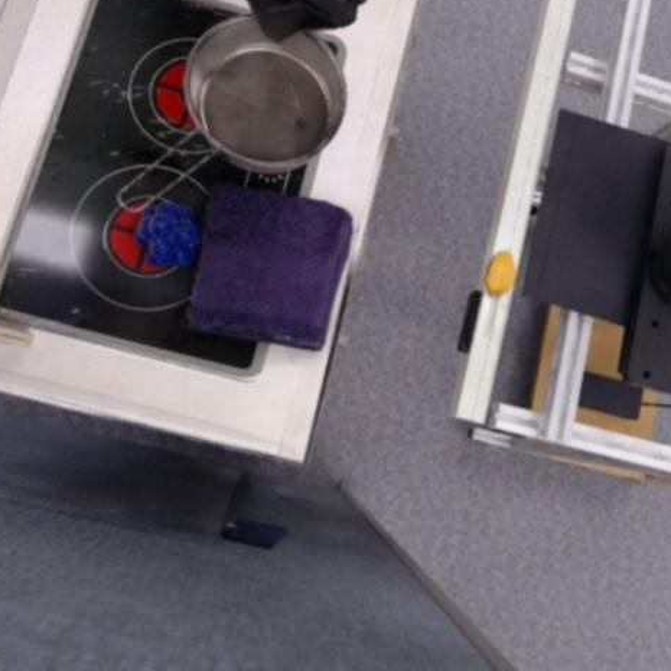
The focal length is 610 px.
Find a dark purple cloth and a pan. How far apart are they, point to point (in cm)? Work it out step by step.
Dark purple cloth: pixel (263, 296), depth ≈ 43.8 cm
Pan: pixel (295, 81), depth ≈ 41.0 cm
Offset across the image ≈ 14.4 cm
Depth offset = 43.8 - 41.0 = 2.8 cm
Distance = √(offset across the image² + depth offset²) = √(14.4² + 2.8²) = 14.7 cm
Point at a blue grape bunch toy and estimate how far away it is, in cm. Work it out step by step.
Position in the image: (162, 221)
Edge pixels: (134, 234), (200, 234)
Span in the image = 200 - 134 = 66 px
True span ≈ 4.5 cm
Depth = focal length × true span / span in the image = 610 × 4.5 / 66 = 41.6 cm
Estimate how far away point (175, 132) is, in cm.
45.9
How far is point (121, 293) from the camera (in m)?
0.438
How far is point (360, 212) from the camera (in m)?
0.475
